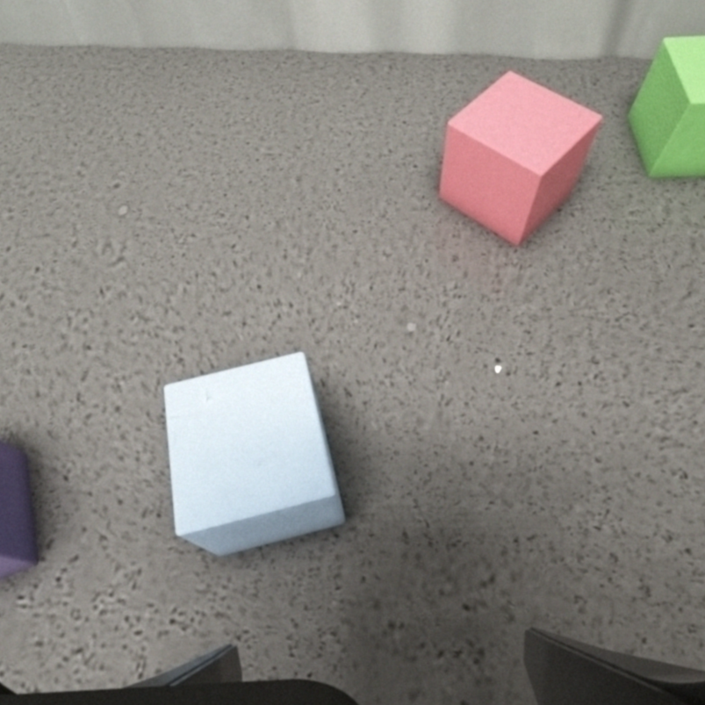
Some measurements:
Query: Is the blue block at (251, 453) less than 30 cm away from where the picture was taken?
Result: Yep
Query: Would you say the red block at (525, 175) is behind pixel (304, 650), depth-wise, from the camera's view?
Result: Yep
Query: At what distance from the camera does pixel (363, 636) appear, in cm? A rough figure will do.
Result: 22 cm
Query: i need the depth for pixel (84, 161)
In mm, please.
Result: 347 mm
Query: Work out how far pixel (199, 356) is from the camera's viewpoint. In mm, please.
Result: 280 mm
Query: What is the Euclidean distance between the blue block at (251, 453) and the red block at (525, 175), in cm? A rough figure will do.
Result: 18 cm
